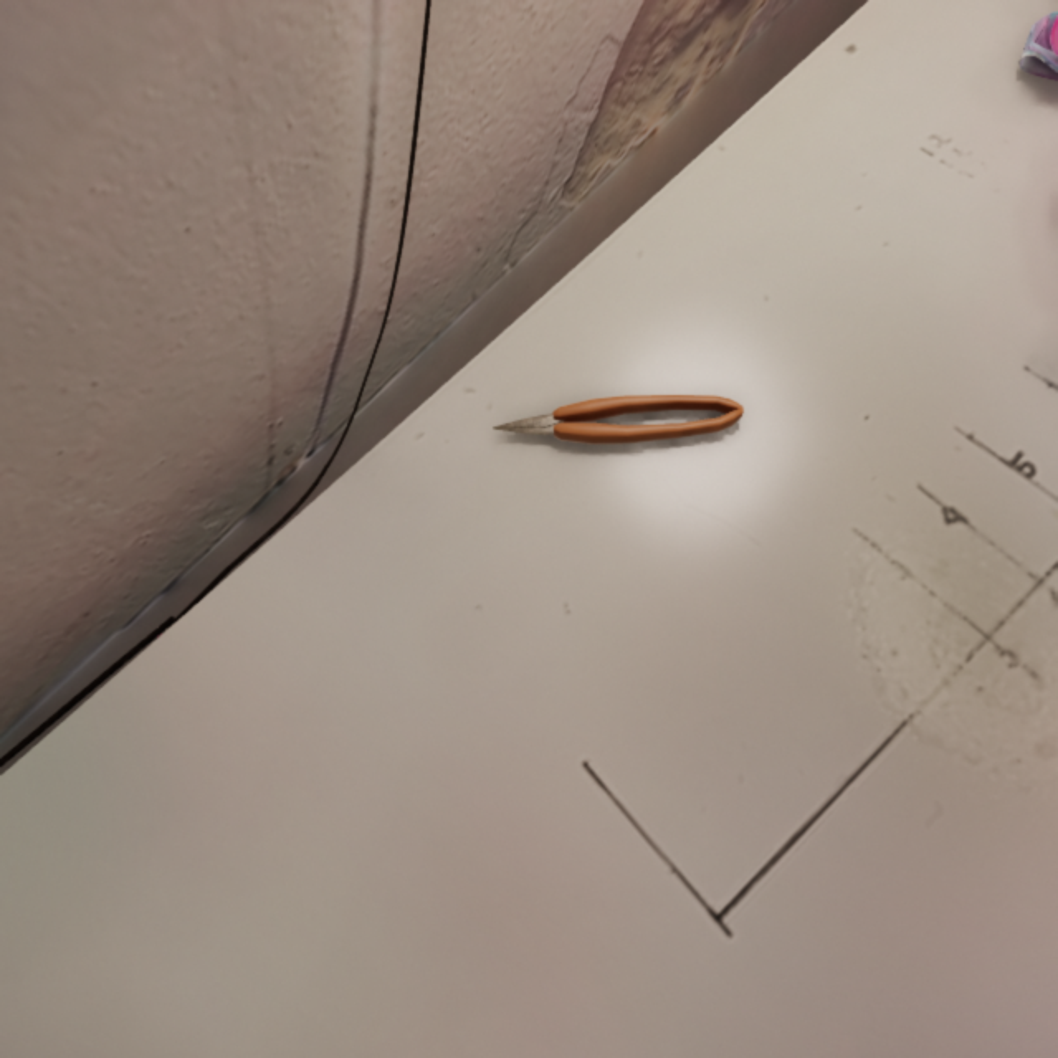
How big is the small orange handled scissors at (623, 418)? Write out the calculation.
True size ≈ 10.2 cm
Opposite edges: (502, 430), (743, 408)
Apparent size = √((743 - 502)² + (430 - 408)²) = 242 px
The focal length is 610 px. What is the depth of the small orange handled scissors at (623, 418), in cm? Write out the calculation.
Depth = focal length × true size / apparent size = 610 × 10.2 / 242 = 25.7 cm
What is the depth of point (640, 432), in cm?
25.4
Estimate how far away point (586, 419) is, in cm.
26.4
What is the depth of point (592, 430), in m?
0.256
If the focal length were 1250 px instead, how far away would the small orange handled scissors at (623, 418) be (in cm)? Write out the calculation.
Depth = focal length × true size / apparent size = 1250 × 10.2 / 242 = 52.7 cm
